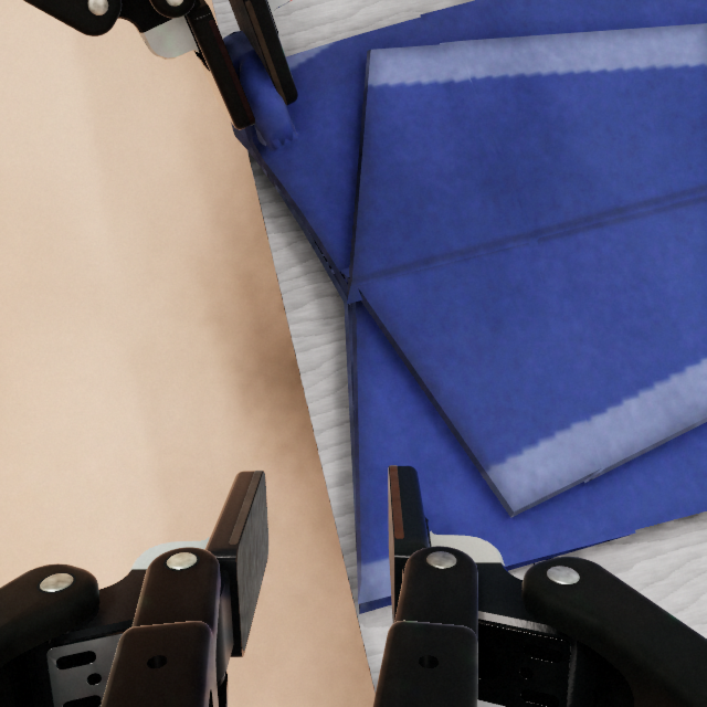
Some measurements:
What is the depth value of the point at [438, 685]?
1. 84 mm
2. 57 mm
1

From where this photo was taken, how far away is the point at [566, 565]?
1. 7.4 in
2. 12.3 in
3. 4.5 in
3

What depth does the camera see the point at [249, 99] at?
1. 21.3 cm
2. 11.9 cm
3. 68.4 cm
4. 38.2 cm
1

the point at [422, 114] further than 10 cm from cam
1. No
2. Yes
2

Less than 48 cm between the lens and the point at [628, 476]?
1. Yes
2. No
1

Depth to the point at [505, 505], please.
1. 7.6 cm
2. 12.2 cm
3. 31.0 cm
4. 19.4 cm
4

